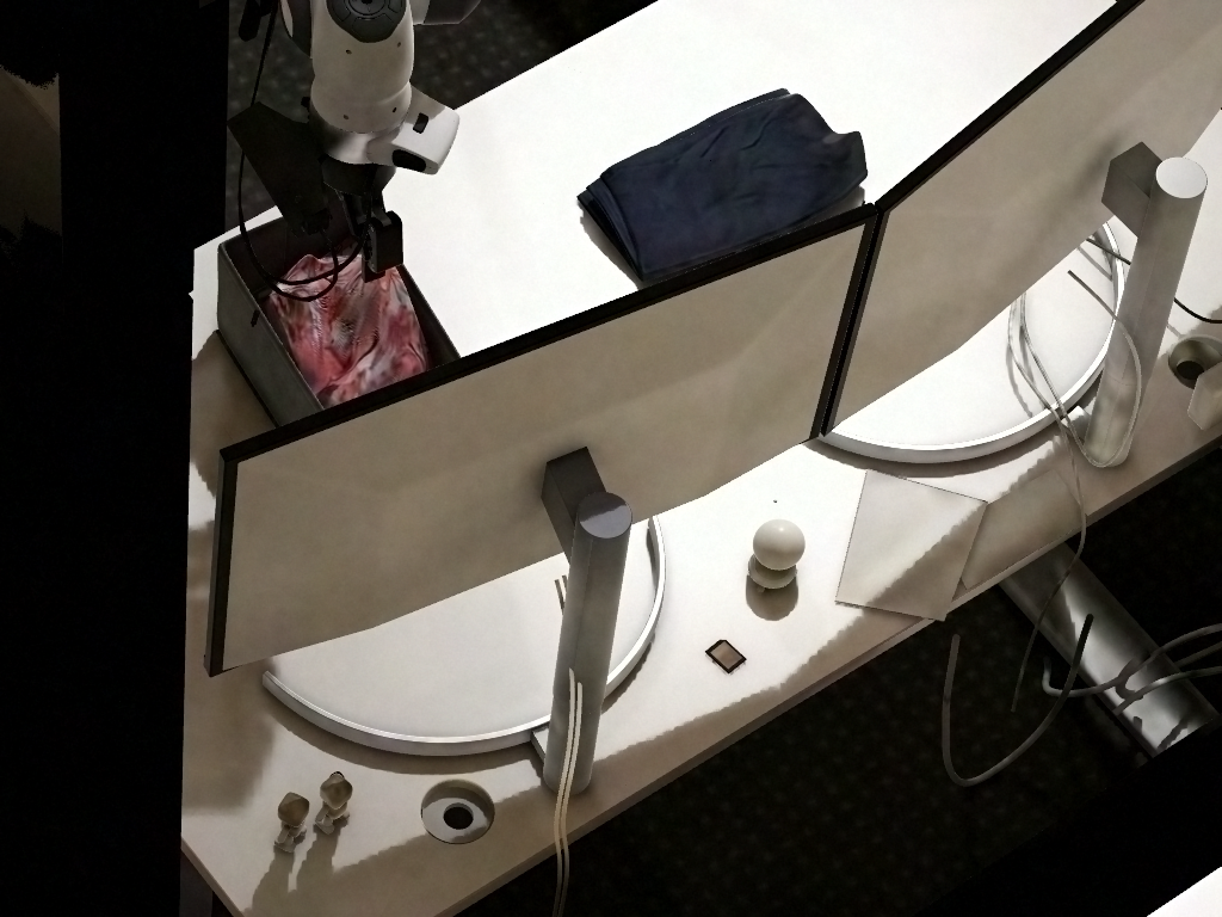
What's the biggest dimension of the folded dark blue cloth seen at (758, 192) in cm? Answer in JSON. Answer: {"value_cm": 25}
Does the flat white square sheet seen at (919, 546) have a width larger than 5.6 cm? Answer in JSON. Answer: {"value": true}
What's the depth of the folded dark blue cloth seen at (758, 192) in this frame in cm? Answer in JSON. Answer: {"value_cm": 482}
